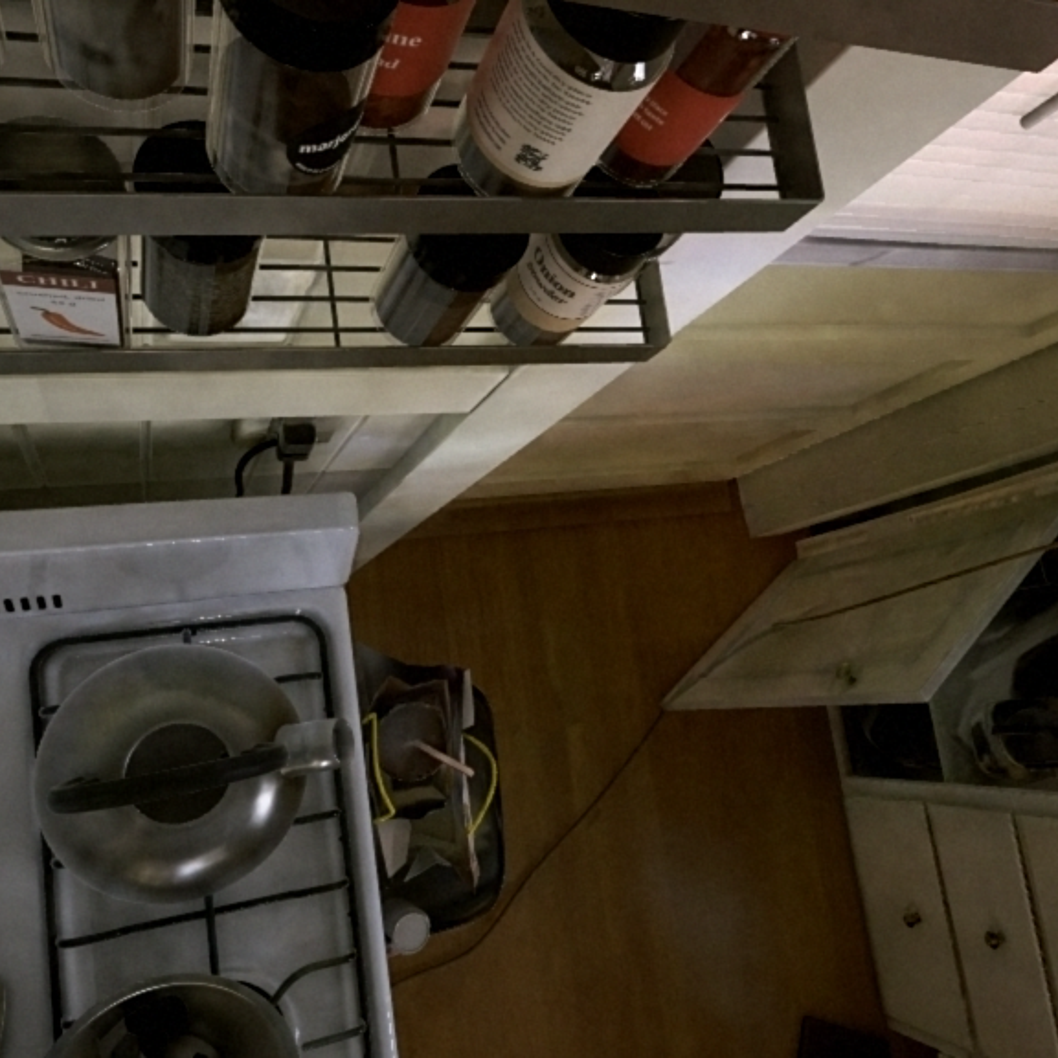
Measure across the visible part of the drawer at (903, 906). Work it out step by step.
Real size ~ 45.6 cm
Endpoints: (882, 799), (929, 1033)
Apparent size = sqrt((929 - 882)**2 + (1033 - 799)**2) = 239 px
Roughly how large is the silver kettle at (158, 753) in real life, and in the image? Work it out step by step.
Real size ~ 17.9 cm
Endpoints: (80, 685), (272, 852)
Apparent size = sqrt((272 - 80)**2 + (852 - 685)**2) = 254 px
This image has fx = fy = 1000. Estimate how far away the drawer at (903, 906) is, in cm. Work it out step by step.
Depth = focal length * real size / apparent size = 1000 * 45.6 / 239 = 190.8 cm
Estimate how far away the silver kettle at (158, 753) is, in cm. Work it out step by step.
Depth = focal length * real size / apparent size = 1000 * 17.9 / 254 = 70.5 cm
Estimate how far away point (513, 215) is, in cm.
33.4
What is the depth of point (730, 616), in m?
2.12
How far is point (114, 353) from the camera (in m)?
0.39
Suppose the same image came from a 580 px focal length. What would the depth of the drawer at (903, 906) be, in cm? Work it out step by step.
Depth = focal length * real size / apparent size = 580 * 45.6 / 239 = 110.7 cm
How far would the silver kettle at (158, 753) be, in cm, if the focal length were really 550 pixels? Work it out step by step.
Depth = focal length * real size / apparent size = 550 * 17.9 / 254 = 38.8 cm
